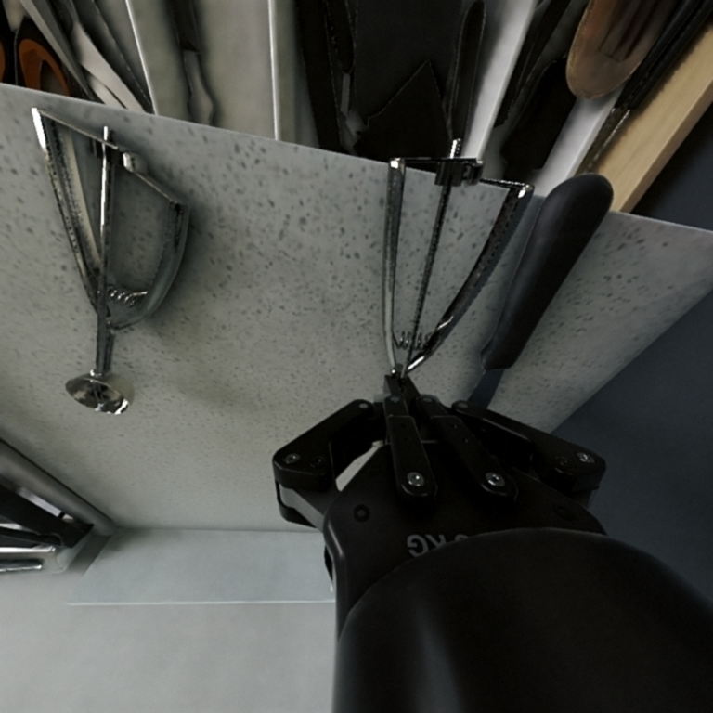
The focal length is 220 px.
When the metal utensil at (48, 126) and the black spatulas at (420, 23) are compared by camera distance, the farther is the black spatulas.
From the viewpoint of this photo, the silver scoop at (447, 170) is 85 millimeters away.
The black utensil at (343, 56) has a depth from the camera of 183 millimeters.
